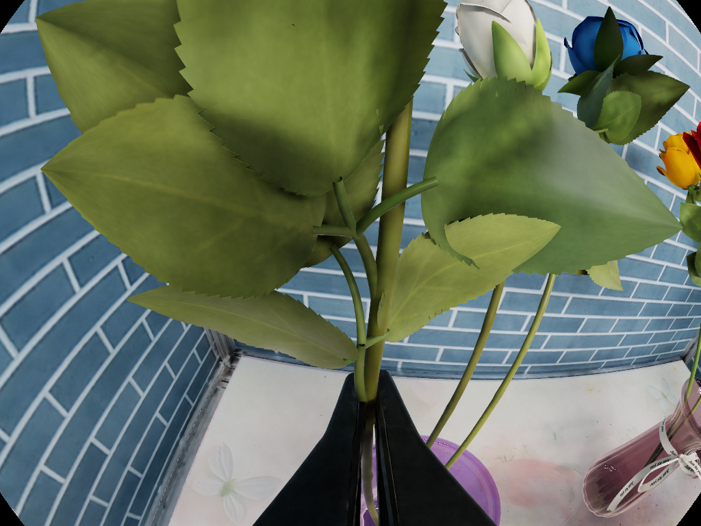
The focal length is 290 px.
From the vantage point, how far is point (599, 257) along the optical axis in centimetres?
6.1

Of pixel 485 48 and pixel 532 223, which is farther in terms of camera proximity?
pixel 485 48

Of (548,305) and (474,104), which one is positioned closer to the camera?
(474,104)

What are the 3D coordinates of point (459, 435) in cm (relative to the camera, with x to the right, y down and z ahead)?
(15.7, 24.7, 34.3)

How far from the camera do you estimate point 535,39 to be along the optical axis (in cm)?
8.2

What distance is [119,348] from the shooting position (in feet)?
0.79

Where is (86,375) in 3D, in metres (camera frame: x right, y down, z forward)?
(-0.262, 0.112, 0.186)

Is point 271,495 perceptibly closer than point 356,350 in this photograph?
No

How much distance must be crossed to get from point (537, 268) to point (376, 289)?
50mm

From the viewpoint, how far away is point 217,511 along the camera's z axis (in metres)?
0.23

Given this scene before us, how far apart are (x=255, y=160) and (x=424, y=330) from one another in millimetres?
421

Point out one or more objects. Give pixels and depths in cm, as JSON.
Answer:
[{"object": "blue rose", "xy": [624, 87], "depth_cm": 8.1}]

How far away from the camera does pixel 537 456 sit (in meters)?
0.29

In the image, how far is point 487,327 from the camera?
0.12 metres

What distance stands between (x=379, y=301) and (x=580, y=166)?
0.07 m

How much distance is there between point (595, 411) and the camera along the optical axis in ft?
1.10

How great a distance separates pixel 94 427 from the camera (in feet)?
0.59

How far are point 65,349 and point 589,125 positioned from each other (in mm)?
410
